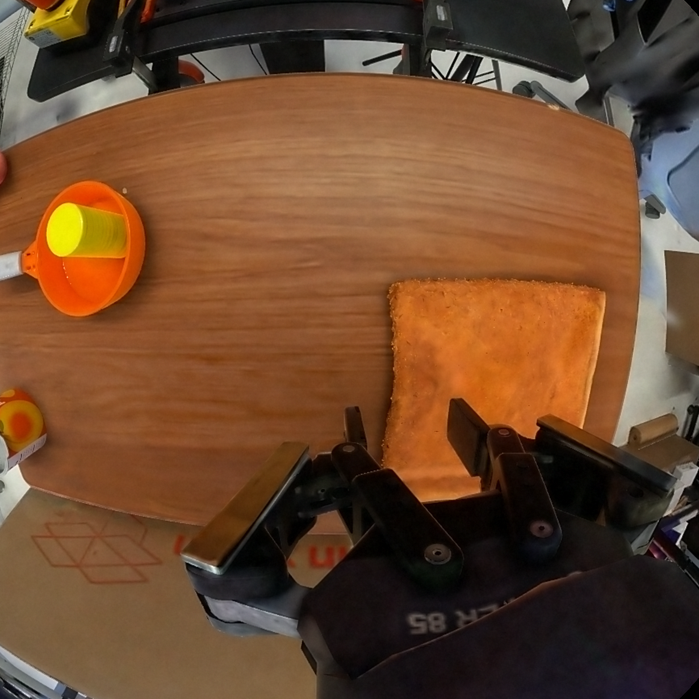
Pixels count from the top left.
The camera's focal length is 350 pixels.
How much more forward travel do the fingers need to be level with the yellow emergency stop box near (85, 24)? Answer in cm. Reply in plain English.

Ignoring sideways offset, the yellow emergency stop box near (85, 24) is ahead of the fingertips along the gripper's axis by 8.8 cm.

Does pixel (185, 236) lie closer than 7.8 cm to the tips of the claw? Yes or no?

No.

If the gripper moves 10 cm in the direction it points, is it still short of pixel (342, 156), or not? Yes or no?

No.

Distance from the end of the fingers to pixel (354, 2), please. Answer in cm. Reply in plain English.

Distance from the claw tips to pixel (354, 2) is estimated at 34.1 cm.

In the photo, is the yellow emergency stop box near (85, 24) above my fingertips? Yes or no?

Yes.

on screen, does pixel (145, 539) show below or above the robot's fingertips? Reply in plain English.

Pixel (145, 539) appears below the robot's fingertips in the picture.

